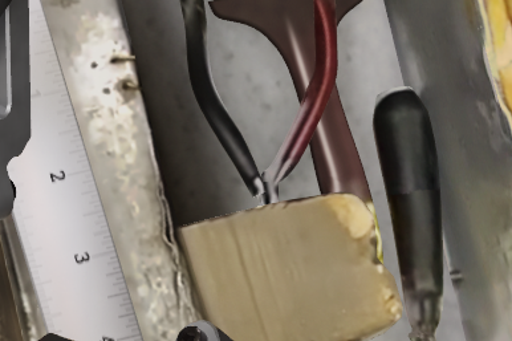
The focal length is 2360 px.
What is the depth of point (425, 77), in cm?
91.7
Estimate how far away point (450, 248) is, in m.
0.918
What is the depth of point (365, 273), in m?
0.715
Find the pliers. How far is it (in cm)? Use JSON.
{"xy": [219, 118], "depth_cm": 91.5}
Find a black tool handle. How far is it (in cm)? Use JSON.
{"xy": [413, 242], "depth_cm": 90.5}
